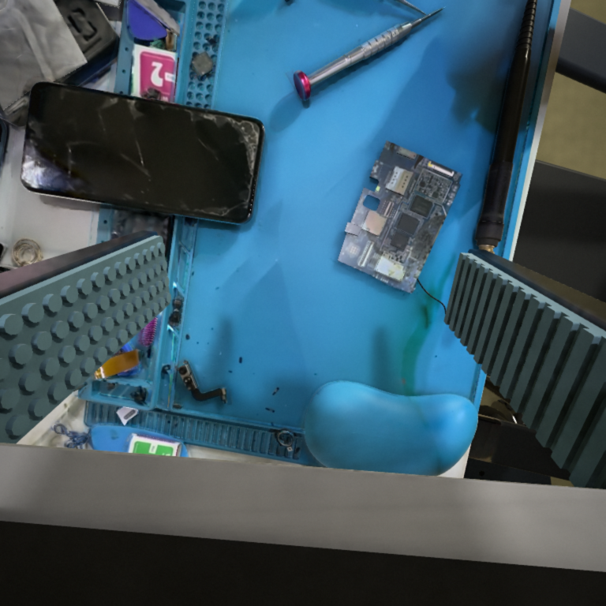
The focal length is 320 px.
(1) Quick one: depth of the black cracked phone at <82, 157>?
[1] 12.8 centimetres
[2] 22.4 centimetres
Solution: [2] 22.4 centimetres
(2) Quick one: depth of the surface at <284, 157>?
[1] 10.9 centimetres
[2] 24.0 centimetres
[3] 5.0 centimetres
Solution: [2] 24.0 centimetres
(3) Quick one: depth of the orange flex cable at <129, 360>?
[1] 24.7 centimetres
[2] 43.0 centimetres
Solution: [1] 24.7 centimetres
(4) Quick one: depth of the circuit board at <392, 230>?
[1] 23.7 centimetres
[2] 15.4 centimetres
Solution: [1] 23.7 centimetres
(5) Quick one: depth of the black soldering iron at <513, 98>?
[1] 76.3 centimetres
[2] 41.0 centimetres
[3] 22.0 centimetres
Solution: [3] 22.0 centimetres
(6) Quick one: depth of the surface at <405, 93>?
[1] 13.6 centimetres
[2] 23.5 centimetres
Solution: [2] 23.5 centimetres
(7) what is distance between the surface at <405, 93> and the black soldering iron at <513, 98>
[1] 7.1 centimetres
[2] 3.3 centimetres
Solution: [1] 7.1 centimetres
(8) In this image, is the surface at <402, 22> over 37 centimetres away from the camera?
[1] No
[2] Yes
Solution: [1] No
